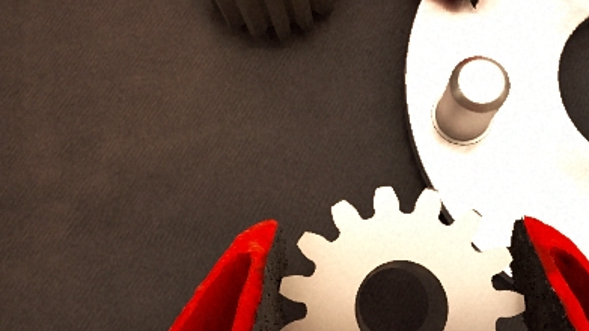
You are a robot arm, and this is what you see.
1. What depth does the camera see the spot at pixel (463, 200) at, in cm?
about 13.8 cm
2. Guess how far the spot at pixel (109, 247) is from the lens. (in cm)
about 15.7 cm
3. From where this photo was taken, how far away is the spot at pixel (220, 23), in cm?
about 16.9 cm
